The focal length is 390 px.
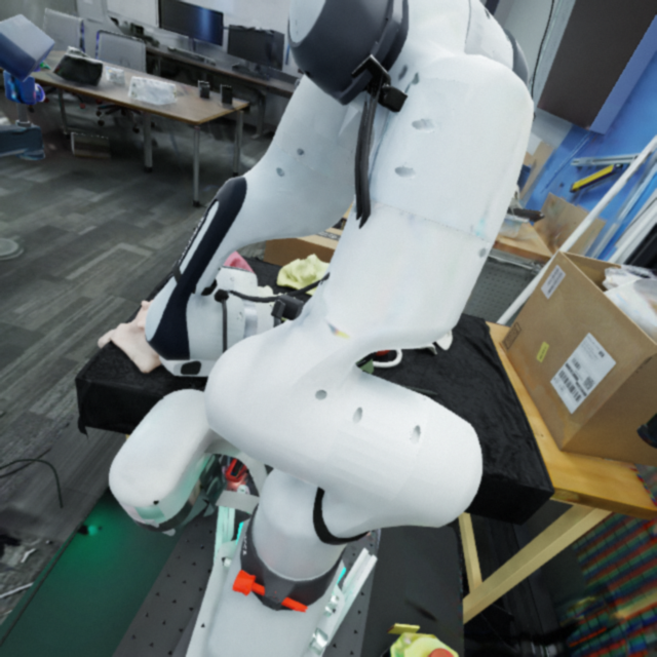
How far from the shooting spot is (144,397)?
758 millimetres

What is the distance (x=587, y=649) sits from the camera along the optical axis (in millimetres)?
1167

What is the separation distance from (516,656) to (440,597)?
1.053 m

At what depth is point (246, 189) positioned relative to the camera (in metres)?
0.425

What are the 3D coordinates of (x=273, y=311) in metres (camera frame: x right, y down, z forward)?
(-0.038, -0.012, 0.270)

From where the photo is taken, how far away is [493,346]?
1160mm

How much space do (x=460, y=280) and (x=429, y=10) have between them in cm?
18.3

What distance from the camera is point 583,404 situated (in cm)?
84.1

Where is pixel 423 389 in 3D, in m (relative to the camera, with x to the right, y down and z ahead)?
(0.222, 0.143, 0.923)

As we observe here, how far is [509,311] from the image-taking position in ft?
5.664

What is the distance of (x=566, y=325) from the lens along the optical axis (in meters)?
0.934

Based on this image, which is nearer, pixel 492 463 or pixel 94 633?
pixel 94 633

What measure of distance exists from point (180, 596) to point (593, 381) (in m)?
0.848

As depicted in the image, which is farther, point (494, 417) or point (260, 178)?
point (494, 417)

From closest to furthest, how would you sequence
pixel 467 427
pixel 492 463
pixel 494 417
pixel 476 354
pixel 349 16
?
pixel 349 16 → pixel 467 427 → pixel 492 463 → pixel 494 417 → pixel 476 354

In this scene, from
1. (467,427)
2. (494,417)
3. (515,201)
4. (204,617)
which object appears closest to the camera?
(467,427)

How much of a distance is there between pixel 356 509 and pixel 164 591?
392 millimetres

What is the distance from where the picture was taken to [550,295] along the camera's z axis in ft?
3.297

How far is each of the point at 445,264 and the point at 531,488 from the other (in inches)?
28.41

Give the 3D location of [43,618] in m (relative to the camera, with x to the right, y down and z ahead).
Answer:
(-0.364, 0.370, 0.504)

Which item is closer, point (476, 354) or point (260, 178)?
point (260, 178)

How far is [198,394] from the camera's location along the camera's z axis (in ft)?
1.799

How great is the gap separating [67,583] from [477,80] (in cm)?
73.1
